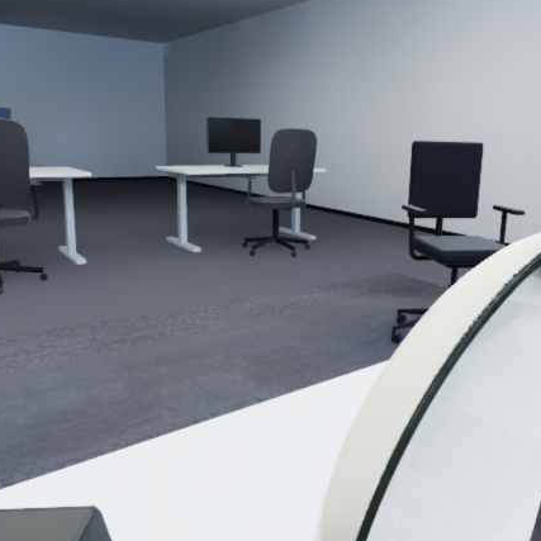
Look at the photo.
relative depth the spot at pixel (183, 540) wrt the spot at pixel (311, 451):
-12 centimeters
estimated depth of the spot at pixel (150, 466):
56 centimeters
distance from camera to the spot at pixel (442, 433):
17 centimeters
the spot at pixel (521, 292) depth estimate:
17 centimeters
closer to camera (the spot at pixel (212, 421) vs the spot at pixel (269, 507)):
the spot at pixel (269, 507)
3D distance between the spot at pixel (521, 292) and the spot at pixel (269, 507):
38 centimeters
